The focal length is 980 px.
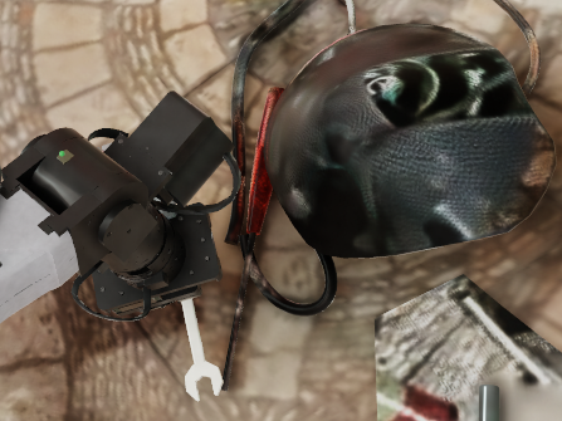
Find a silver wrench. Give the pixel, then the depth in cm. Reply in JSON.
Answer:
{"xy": [199, 367], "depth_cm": 85.2}

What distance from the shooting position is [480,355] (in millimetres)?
918

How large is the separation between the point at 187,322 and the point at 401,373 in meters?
0.205

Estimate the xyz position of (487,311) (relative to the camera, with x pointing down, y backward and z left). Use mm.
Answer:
(91, -931, -190)

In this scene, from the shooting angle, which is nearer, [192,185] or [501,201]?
[192,185]

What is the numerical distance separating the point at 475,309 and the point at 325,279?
0.466 feet

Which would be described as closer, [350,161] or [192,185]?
[192,185]

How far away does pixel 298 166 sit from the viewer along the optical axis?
0.900 meters

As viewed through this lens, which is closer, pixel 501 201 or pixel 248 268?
pixel 501 201

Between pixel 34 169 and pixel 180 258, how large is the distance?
0.181 m

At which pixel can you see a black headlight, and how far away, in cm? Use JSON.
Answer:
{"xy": [365, 120], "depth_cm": 84.8}

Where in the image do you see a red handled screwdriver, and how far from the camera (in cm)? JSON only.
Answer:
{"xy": [262, 184], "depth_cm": 98.5}

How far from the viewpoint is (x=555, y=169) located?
0.935 meters

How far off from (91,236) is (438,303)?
42.3 centimetres

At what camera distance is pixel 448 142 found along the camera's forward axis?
0.874 metres

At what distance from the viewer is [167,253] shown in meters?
0.742

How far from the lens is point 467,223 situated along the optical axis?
2.922ft

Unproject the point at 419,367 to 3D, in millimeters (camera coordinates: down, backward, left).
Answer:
(142, -922, -126)

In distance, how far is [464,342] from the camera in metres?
0.924

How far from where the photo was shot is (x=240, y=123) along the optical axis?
3.380 feet
